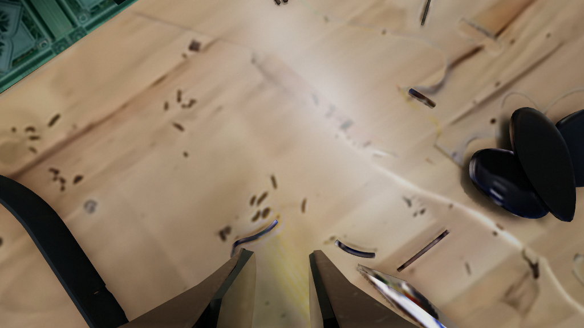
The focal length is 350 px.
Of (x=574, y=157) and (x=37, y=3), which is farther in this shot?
(x=37, y=3)

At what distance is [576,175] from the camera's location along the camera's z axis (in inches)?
7.09

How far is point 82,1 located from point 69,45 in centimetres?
9.7

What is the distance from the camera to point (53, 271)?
16.5 centimetres

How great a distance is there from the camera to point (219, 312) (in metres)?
0.068

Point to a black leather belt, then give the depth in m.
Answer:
[67, 258], 0.175 m

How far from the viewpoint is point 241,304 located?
0.310 ft

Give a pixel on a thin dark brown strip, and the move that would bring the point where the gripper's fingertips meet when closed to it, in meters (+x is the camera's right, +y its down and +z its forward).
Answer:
(439, 237), offset (0.085, 0.011, 0.069)

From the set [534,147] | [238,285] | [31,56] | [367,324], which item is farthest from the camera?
[31,56]

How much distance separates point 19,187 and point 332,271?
0.181 meters

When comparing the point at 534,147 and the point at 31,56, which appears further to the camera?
the point at 31,56

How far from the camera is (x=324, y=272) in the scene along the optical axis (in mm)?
93

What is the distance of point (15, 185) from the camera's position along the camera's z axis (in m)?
0.184

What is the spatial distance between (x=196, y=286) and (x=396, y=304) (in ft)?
0.451

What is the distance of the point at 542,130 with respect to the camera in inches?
6.99

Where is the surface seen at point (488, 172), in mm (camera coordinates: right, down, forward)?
(103, 4, 181)

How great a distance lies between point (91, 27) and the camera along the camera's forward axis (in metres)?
0.734

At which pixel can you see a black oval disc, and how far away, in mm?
(530, 131), 179 mm

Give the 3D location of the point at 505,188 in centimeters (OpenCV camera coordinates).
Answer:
(11.1, 1.3, 18.1)

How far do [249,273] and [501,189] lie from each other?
0.470 ft
